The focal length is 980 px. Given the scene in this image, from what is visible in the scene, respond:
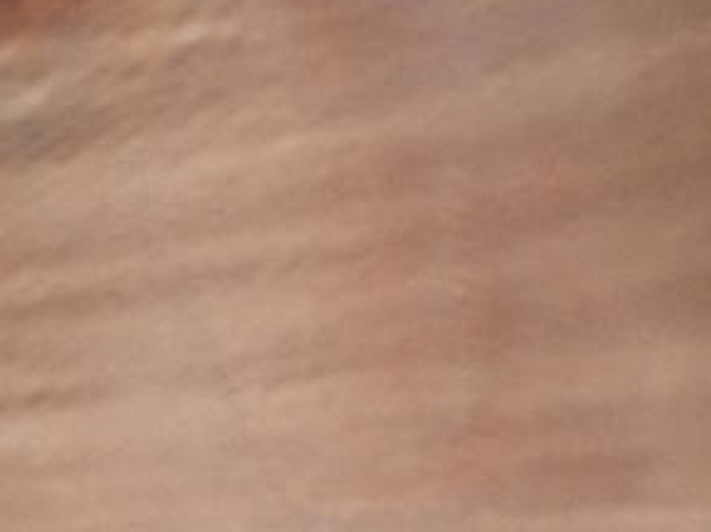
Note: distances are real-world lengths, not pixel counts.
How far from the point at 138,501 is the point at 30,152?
65 millimetres

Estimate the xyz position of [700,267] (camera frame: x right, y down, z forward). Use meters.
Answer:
(0.061, 0.000, 0.170)

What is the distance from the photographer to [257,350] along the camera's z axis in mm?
177

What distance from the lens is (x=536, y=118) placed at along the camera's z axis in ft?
0.568

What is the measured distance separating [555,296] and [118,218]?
0.079 metres

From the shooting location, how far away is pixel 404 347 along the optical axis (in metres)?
0.175

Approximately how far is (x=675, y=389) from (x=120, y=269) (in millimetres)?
101

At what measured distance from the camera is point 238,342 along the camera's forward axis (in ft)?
0.583

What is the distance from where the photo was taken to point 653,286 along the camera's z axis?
0.561 ft

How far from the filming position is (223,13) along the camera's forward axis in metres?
0.178

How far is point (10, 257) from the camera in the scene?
0.181 metres

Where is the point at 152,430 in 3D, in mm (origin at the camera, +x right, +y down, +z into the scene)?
(-36, 30, 179)

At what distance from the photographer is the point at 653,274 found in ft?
0.561

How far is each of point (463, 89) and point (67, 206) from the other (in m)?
0.073

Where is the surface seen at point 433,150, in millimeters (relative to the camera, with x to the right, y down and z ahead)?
(14, -20, 175)

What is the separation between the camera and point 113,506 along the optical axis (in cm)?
18.0
